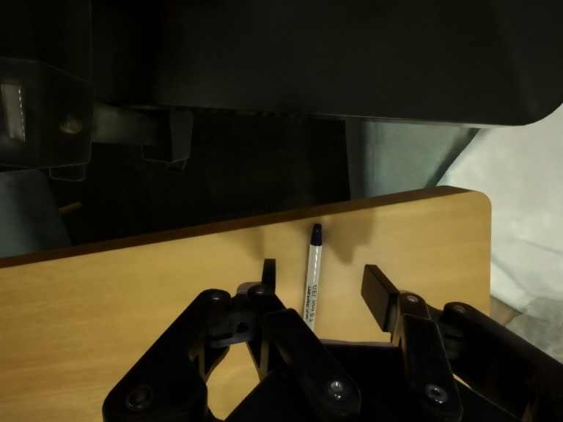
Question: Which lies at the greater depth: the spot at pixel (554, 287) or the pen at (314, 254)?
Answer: The spot at pixel (554, 287)

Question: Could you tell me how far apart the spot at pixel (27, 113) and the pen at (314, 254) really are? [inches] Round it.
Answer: 6 in

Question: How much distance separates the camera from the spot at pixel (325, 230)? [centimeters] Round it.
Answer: 18 cm

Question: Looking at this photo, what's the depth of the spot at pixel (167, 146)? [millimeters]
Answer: 161 mm

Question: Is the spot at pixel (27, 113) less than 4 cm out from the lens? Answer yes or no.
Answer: No

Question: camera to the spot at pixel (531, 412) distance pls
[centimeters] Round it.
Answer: 8 cm

